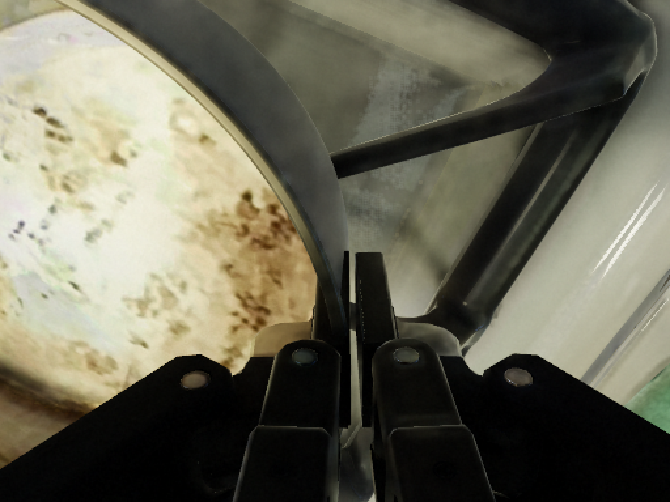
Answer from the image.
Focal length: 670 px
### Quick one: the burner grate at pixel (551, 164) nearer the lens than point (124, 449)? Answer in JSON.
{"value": false}

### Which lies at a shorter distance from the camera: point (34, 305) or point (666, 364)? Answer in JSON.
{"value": "point (34, 305)"}

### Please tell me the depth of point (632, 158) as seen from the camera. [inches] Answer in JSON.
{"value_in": 8.5}

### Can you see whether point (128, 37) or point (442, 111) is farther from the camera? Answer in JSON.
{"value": "point (442, 111)"}

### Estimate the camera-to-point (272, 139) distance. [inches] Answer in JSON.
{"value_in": 4.9}

